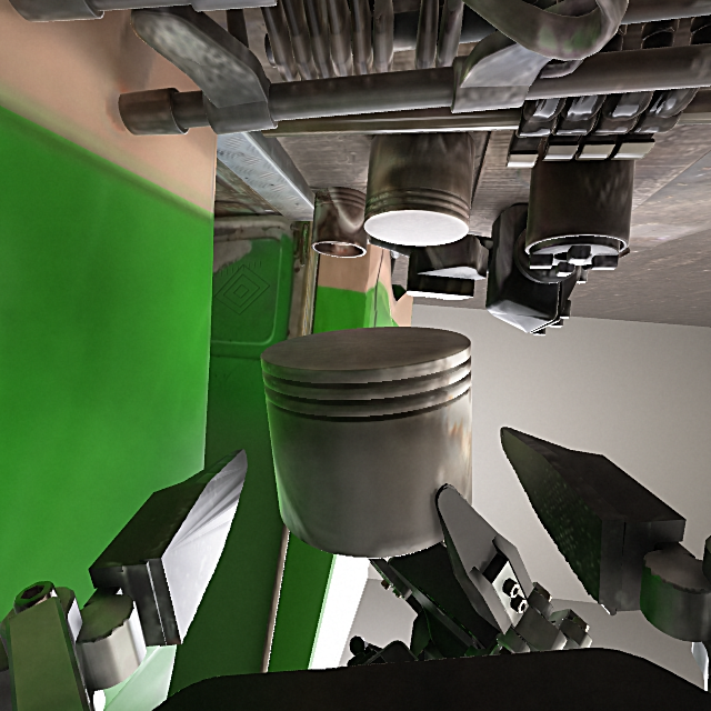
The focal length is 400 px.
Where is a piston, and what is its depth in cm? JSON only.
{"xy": [378, 438], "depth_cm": 11.5}
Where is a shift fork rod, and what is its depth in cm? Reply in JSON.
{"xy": [483, 71], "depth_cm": 14.5}
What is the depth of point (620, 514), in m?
0.075
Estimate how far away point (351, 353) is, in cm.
13.1
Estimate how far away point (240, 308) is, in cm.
85.8
